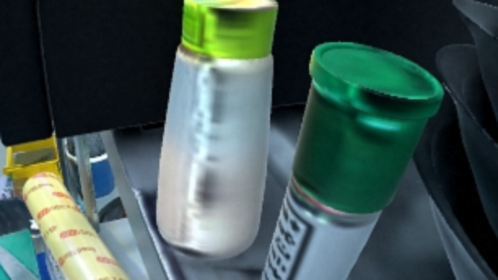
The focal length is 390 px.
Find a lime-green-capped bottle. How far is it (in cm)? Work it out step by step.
Position in the image: (207, 228)
Opposite edges: (161, 147), (266, 160)
Apparent size = sqrt((266 - 161)^2 + (160 - 147)^2) = 106 px
Real size ≈ 3.4 cm
Distance from the camera = focal length * real size / apparent size = 390 * 3.4 / 106 = 12.5 cm
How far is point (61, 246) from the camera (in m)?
0.71
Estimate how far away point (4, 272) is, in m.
0.72
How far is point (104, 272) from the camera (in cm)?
65.9
